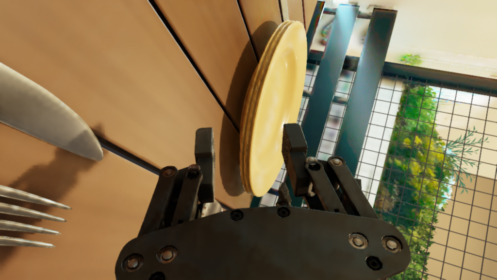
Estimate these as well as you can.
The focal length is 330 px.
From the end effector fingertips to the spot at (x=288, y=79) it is 13.2 in.
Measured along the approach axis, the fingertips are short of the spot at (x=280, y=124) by 10.9 in.
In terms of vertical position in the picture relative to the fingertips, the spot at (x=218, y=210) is further down.
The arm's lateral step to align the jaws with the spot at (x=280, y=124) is 2.7 in to the right.
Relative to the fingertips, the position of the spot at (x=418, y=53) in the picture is higher.
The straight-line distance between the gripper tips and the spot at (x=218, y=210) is 8.4 in.
